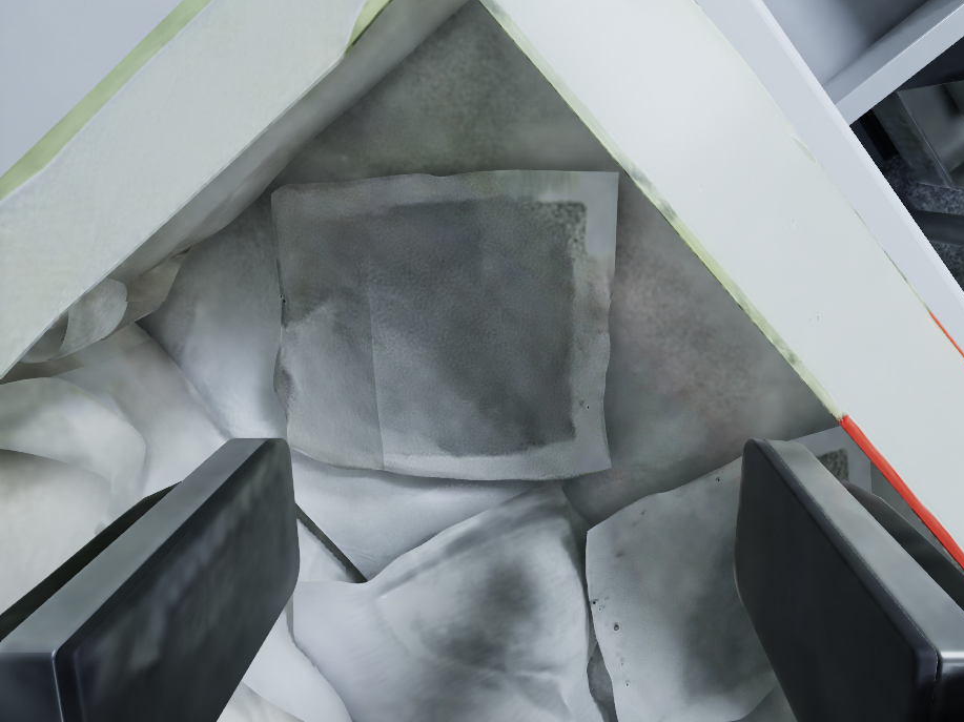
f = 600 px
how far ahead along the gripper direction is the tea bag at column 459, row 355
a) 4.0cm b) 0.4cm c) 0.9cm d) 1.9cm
a) 4.0cm
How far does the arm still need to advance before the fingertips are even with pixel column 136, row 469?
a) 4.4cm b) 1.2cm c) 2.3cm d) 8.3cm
c) 2.3cm
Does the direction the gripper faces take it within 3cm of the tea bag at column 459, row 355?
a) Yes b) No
a) Yes
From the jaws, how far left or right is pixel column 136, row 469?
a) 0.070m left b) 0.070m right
a) 0.070m left
